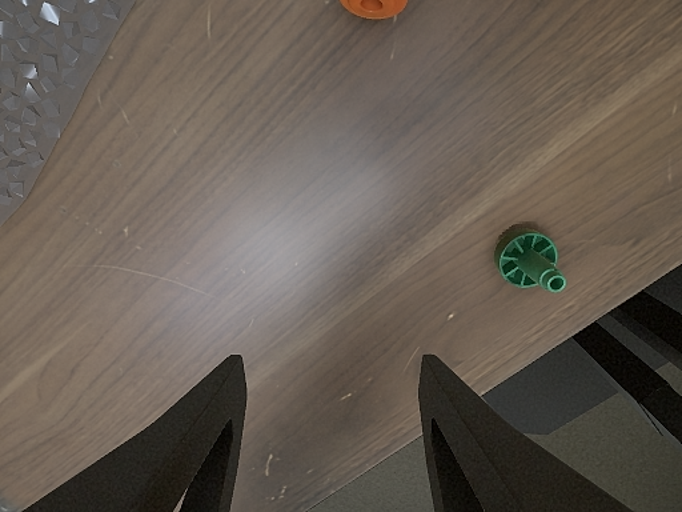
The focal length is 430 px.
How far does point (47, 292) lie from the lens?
0.28m

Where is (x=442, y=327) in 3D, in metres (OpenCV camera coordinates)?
(0.067, 0.047, 0.284)

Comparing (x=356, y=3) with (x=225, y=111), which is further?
(x=225, y=111)

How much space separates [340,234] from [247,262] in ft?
0.20

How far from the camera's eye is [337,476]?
12.79 inches

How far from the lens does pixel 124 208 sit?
0.845ft

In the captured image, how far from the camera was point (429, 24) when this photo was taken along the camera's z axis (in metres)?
0.23

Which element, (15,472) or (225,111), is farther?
(15,472)

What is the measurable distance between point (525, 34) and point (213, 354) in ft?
0.87

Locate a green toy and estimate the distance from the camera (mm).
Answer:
[516, 258], 253 mm

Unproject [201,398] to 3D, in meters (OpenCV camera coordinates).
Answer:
(-0.026, 0.027, 0.081)

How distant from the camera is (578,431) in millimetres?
1381

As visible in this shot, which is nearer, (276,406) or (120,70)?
(120,70)

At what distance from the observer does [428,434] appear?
3.88 inches

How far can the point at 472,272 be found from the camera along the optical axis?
0.27 metres

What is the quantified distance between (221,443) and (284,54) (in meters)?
0.20

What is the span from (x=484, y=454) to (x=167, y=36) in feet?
0.81

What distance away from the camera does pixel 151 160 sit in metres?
0.25
